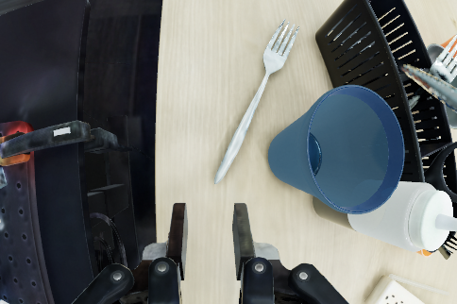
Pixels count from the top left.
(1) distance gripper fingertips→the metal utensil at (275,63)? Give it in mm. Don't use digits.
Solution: one hundred ninety-six millimetres
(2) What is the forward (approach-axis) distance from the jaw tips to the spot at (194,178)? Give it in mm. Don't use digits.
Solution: one hundred two millimetres
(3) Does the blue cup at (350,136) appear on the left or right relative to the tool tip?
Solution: right
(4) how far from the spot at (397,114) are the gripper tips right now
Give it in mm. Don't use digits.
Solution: one hundred seventy-nine millimetres
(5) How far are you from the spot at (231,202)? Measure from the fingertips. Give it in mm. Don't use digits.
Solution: one hundred nineteen millimetres
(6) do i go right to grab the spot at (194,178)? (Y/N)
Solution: N
